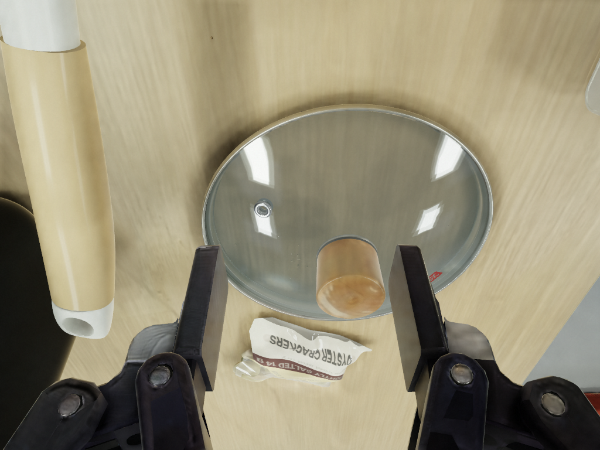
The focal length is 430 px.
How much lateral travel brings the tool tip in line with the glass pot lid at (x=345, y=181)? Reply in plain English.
0.020 m to the right.
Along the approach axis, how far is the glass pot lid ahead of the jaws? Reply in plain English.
I'd say 0.076 m.
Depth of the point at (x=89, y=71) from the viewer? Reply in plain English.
Roughly 0.131 m.
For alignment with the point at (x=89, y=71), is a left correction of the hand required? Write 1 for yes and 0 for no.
1
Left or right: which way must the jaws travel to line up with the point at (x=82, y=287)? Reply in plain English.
My answer: left.
